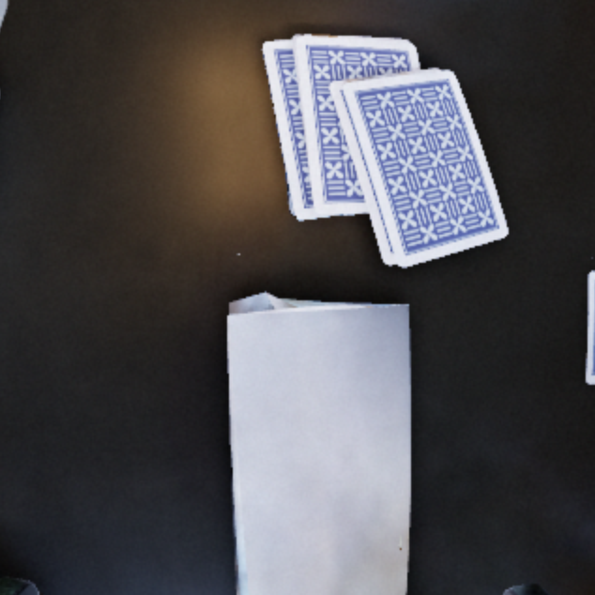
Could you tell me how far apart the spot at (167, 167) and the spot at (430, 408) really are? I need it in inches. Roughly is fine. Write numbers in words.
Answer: six inches
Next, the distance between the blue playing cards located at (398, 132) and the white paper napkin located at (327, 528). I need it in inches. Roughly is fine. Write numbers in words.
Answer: seven inches
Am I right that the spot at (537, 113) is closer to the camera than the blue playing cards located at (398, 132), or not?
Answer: no
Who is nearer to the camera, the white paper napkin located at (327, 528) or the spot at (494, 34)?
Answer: the white paper napkin located at (327, 528)
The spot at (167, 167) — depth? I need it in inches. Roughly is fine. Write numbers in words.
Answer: eight inches
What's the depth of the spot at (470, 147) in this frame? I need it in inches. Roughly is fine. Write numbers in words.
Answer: nine inches
